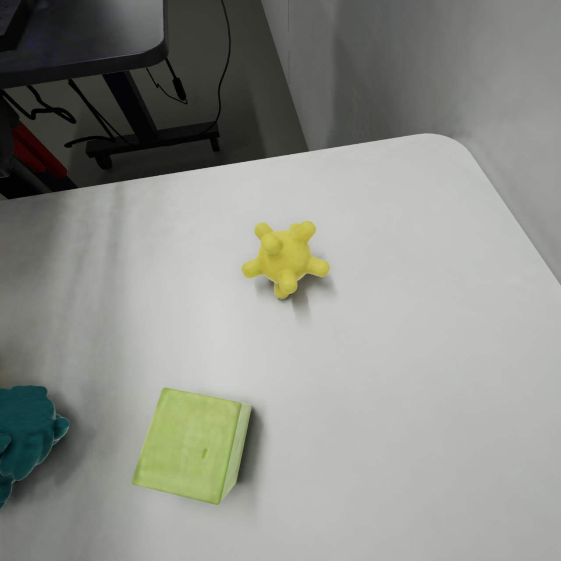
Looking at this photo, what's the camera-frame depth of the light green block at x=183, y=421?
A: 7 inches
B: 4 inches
A
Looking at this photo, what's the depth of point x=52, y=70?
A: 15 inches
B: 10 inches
B
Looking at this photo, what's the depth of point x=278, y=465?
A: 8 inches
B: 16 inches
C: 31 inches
A
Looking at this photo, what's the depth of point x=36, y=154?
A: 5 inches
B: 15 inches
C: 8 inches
B
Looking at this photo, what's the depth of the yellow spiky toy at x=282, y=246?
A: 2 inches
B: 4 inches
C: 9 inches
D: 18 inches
C
